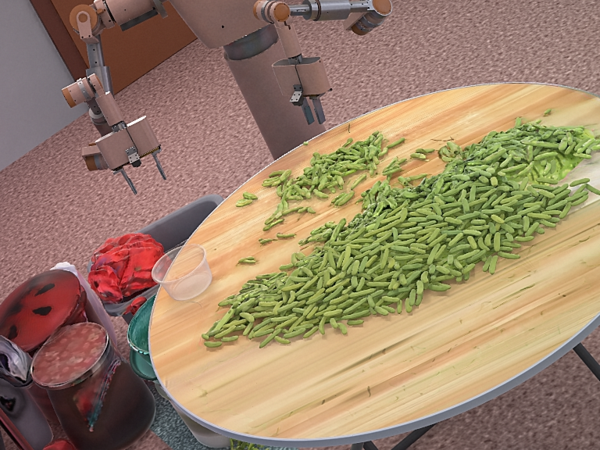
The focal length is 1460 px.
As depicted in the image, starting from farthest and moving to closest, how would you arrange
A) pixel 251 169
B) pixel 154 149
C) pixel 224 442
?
pixel 251 169 → pixel 224 442 → pixel 154 149

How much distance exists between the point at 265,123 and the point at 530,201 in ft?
4.273

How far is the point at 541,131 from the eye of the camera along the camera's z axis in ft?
10.485

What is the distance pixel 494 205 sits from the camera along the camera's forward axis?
302.4 centimetres

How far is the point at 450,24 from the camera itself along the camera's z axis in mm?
5521

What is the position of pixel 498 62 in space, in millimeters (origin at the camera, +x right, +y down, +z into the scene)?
(703, -576, 5147)

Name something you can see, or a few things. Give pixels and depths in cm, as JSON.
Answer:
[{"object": "clear plastic cup", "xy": [193, 268], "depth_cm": 335.0}, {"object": "red carrier bag", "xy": [117, 266], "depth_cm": 426.1}, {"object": "dark red round lid", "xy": [58, 298], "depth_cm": 431.3}, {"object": "reddish-brown bar", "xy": [8, 424], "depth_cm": 392.7}, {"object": "round mottled red lid", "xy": [64, 362], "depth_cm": 414.3}]

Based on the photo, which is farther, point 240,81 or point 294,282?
point 240,81

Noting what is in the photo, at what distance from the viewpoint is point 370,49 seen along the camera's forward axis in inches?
221.11

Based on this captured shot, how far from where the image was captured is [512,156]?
3.146 meters

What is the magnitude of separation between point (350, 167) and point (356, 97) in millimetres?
1964

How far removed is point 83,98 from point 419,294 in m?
1.221

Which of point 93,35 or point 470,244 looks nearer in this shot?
point 470,244

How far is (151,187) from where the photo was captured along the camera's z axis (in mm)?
5418

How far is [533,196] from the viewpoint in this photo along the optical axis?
3020mm

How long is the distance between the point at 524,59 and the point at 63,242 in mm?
1793

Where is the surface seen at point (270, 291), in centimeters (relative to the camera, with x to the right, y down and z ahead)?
(-6.3, 14.4, 314.5)

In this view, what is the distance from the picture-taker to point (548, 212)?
2974 millimetres
